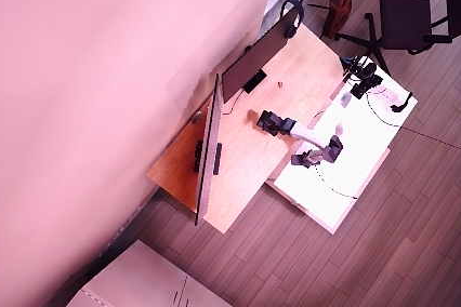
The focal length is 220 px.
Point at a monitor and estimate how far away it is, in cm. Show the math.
Pixel: (203, 170)
Opposite edges: (197, 224), (218, 78)
Apparent span = sqrt((218 - 197)^2 + (224 - 78)^2) = 148 px
True span: about 60.4 cm
Depth = focal length * true span / apparent span = 220 * 60.4 / 148 = 89.8 cm
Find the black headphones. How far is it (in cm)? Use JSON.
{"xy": [290, 28], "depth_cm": 109.7}
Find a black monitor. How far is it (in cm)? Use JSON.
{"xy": [238, 72], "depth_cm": 105.4}
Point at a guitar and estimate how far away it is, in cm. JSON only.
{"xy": [339, 17], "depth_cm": 204.1}
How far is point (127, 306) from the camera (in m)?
1.21
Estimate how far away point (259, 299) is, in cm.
211.3
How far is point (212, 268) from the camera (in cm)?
205.7
